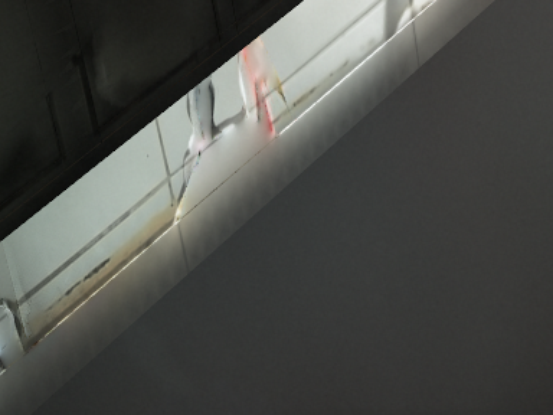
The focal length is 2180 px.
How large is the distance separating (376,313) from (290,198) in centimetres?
24.5

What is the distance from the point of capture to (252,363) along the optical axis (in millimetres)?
2234

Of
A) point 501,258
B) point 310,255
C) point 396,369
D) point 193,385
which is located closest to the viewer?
point 193,385

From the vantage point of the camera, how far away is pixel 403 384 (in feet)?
8.218

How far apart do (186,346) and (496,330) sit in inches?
25.58

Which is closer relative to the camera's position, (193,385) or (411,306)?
(193,385)

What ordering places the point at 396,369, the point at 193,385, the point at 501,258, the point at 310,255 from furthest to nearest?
the point at 501,258 > the point at 396,369 > the point at 310,255 > the point at 193,385

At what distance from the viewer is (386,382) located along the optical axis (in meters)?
2.471

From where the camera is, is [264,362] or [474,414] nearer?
[264,362]

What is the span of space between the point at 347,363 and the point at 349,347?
0.059 ft

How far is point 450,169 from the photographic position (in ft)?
8.234

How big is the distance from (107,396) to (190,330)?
0.133m

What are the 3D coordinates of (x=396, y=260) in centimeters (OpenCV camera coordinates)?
(13.4, 5.9, 244.3)

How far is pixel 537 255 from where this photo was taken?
2734mm

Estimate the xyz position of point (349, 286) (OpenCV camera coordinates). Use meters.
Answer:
(0.079, 0.085, 2.367)

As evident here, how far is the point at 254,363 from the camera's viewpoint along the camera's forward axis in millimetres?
2237

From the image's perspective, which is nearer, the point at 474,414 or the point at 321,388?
the point at 321,388

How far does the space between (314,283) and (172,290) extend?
25.5 cm

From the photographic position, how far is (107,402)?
2039 millimetres

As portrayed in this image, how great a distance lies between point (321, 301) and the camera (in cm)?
232.6

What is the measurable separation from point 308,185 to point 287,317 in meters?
0.140

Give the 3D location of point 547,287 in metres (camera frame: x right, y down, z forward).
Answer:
(0.344, 0.101, 2.773)

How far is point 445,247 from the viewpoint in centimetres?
253.2
